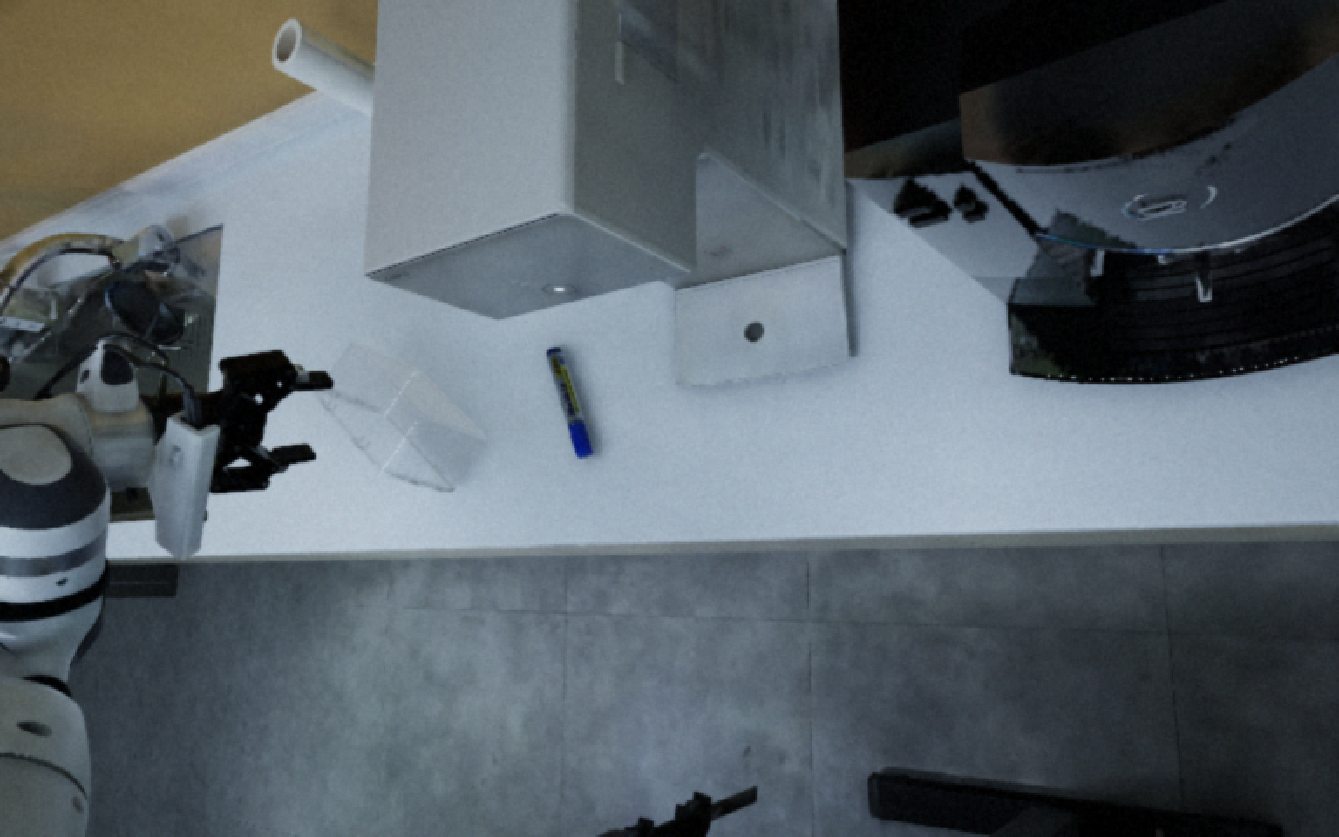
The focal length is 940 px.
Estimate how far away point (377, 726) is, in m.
2.360
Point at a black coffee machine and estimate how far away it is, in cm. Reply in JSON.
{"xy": [1155, 129], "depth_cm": 38.6}
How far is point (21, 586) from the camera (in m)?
0.678
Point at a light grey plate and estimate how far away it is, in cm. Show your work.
Pixel: (809, 311)
Endpoints: (751, 279), (765, 374)
Size in the image = √((765 - 751)² + (374 - 279)²) = 96 px
Actual size ≈ 9.2 cm
Depth = focal length × actual size / size in the image = 940 × 9.2 / 96 = 90.1 cm
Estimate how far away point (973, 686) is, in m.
1.551
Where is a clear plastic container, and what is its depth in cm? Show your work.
Pixel: (365, 405)
Endpoints: (338, 361), (456, 479)
Size in the image = √((456 - 338)² + (479 - 361)²) = 167 px
Actual size ≈ 18.6 cm
Depth = focal length × actual size / size in the image = 940 × 18.6 / 167 = 104.7 cm
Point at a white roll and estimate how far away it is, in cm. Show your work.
Pixel: (337, 72)
Endpoints: (317, 88), (339, 43)
Size in the image = √((339 - 317)² + (88 - 43)²) = 50 px
Actual size ≈ 5.6 cm
Depth = focal length × actual size / size in the image = 940 × 5.6 / 50 = 105.3 cm
